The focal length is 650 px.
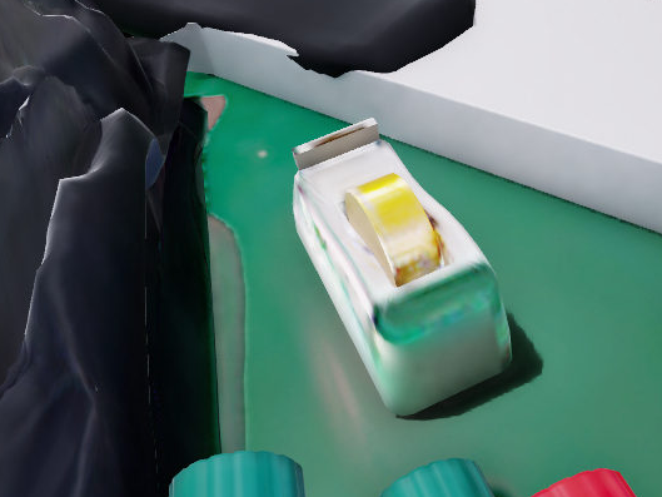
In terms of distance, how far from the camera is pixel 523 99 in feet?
0.967

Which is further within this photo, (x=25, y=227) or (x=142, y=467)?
(x=25, y=227)

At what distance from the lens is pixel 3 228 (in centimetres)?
23.5

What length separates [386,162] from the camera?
276 mm

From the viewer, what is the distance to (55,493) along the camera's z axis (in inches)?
6.80

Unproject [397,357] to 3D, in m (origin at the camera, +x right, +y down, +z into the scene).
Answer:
(0.023, 0.037, 0.221)

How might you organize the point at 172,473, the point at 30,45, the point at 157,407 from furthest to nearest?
1. the point at 30,45
2. the point at 157,407
3. the point at 172,473

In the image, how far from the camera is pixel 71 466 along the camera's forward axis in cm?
17.5

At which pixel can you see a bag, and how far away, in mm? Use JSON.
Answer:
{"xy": [68, 413], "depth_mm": 191}

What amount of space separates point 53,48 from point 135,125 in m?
0.065

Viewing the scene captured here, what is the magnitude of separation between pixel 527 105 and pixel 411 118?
0.063 m

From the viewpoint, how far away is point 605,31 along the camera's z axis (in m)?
0.318

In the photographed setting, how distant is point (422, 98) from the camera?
1.041 feet

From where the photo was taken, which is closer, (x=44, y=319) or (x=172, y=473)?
(x=44, y=319)

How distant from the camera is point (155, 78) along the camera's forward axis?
378 millimetres

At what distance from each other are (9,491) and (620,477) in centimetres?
16.4

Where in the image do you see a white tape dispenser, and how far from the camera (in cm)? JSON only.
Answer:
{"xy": [419, 356], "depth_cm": 22.3}

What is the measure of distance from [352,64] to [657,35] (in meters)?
0.150

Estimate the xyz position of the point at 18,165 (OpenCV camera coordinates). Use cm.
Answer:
(-11.6, -3.1, 24.7)
